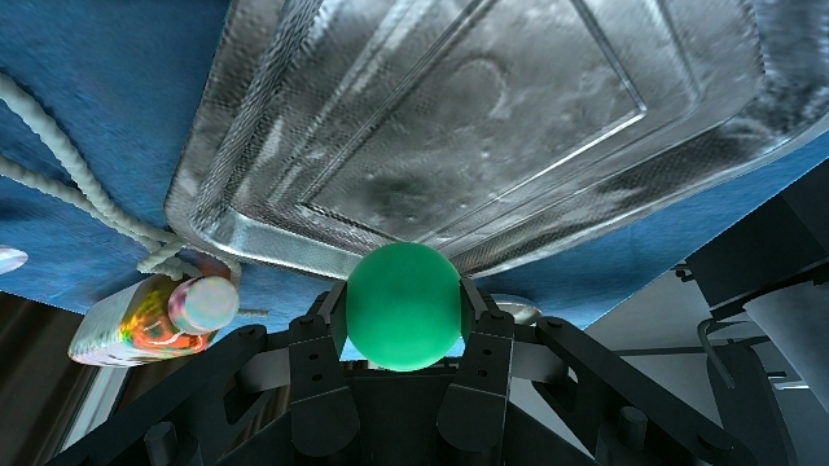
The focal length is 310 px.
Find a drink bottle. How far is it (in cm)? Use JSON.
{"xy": [145, 338], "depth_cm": 21.6}
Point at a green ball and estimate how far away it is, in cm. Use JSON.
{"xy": [419, 315], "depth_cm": 12.9}
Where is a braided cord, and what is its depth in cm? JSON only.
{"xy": [30, 111], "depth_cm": 11.5}
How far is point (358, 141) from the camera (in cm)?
13.7
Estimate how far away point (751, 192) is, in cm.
17.8
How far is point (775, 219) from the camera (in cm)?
29.9
